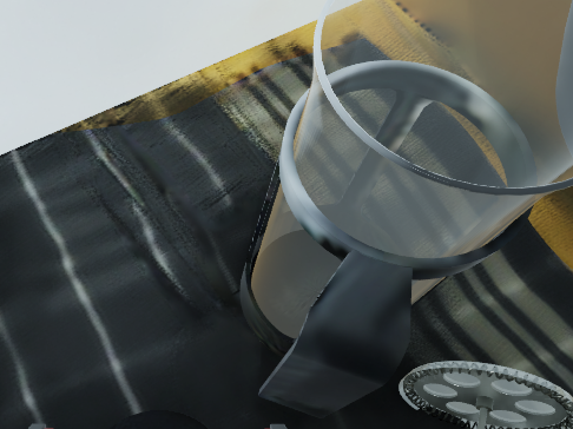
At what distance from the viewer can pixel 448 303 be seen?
0.866 feet

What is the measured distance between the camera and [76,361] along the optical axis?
0.213 meters

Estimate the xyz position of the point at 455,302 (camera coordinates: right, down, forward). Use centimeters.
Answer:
(7.8, 4.5, 26.5)

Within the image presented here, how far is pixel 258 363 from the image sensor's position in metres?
0.225

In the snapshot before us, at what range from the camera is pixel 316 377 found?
156 millimetres

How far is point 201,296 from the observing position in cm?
24.3

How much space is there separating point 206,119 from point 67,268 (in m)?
0.115

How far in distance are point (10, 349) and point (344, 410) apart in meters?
0.155

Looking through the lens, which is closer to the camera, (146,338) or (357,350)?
(357,350)

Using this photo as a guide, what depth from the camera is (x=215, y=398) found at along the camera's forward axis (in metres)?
0.214

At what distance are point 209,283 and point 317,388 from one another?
0.321 feet

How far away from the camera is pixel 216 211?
264 mm

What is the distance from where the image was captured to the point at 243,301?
23.2cm

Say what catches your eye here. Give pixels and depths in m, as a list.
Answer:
- french press plunger (440, 388): 0.218 m
- glass carafe (480, 125): 0.181 m

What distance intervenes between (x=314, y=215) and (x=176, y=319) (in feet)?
0.385

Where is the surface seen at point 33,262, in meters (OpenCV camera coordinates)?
(-0.125, 0.023, 0.234)
